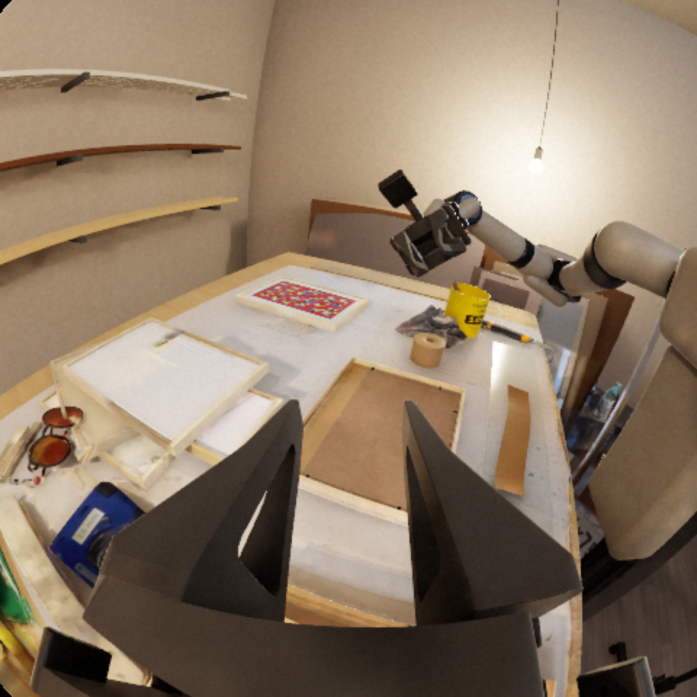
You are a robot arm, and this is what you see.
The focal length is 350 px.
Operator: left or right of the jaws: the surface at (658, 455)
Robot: Hmm, right.
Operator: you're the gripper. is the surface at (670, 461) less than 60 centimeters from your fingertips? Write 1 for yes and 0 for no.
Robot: 1
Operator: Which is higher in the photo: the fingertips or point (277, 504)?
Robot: In the photo, the fingertips appear higher than point (277, 504).
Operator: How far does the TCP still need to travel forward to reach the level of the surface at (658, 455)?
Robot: Something like 10.0 centimeters.
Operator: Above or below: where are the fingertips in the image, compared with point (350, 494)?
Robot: In the image, the fingertips are above point (350, 494).
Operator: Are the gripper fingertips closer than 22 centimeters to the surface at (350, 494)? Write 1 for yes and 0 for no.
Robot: 0
